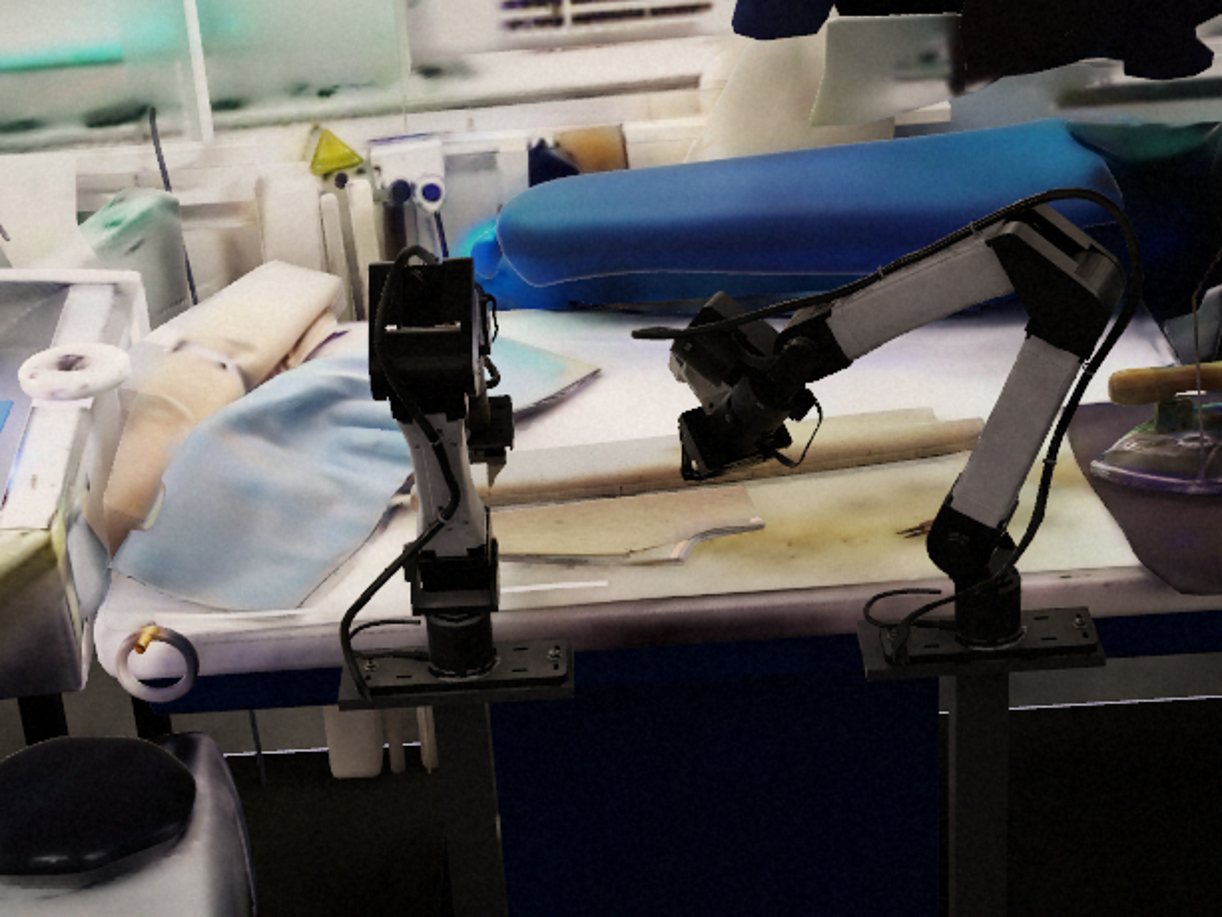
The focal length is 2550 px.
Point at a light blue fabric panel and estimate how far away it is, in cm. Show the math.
Location: (323, 487)
Edge pixels: (195, 424), (366, 540)
Apparent size = sqrt((366 - 195)**2 + (540 - 424)**2) = 207 px
Actual size ~ 23.6 cm
Distance from the camera = focal length * actual size / apparent size = 2550 * 23.6 / 207 = 290.7 cm
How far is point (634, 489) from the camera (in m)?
2.784
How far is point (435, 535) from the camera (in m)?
2.340
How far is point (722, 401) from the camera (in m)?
2.433
